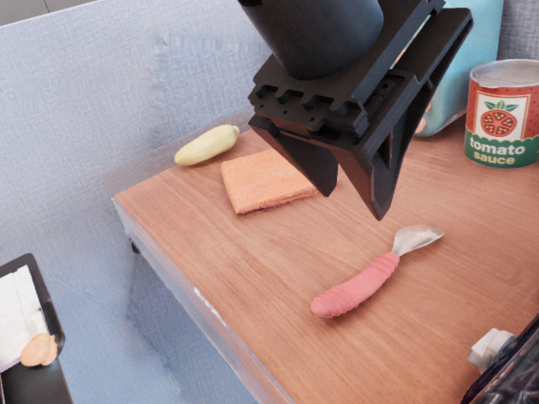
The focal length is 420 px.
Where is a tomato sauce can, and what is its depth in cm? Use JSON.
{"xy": [503, 121], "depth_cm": 36.8}
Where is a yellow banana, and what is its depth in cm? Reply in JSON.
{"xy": [207, 142], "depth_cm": 50.8}
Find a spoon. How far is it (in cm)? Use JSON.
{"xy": [359, 289], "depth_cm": 29.5}
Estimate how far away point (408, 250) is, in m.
0.314
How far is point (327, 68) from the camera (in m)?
0.207
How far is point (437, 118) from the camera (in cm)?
43.1
